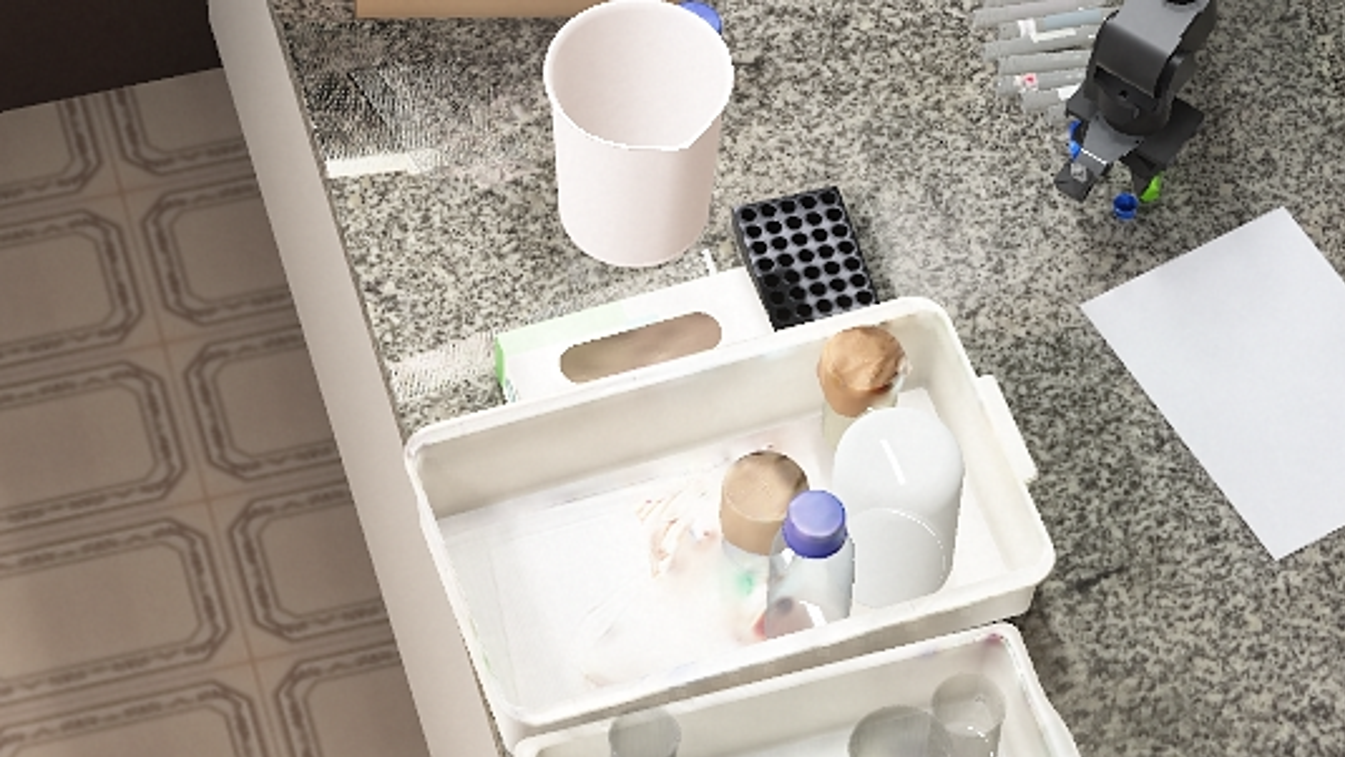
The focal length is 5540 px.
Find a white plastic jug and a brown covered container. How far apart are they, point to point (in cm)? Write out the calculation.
White plastic jug: pixel (659, 69), depth ≈ 463.5 cm
Brown covered container: pixel (850, 378), depth ≈ 447.2 cm
Difference in the image plane ≈ 30.9 cm
Depth difference = 463.5 - 447.2 = 16.3 cm
Distance = sqrt(difference in the image plane^2 + depth difference^2) = sqrt(30.9^2 + 16.3^2) = 34.9 cm
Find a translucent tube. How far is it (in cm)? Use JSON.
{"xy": [1016, 13], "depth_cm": 480.6}
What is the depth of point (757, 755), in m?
4.404
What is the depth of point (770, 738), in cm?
440.2
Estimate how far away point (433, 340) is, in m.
4.611
